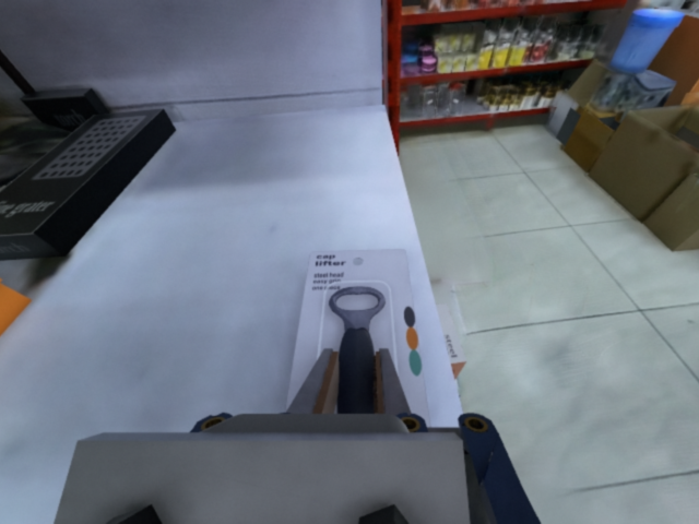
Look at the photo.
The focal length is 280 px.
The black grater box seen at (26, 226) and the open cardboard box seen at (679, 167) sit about 84.8 in from each other.
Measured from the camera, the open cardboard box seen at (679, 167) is 47.8 in away.
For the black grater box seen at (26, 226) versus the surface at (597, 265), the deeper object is the surface at (597, 265).
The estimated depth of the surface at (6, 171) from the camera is 13.4 in.
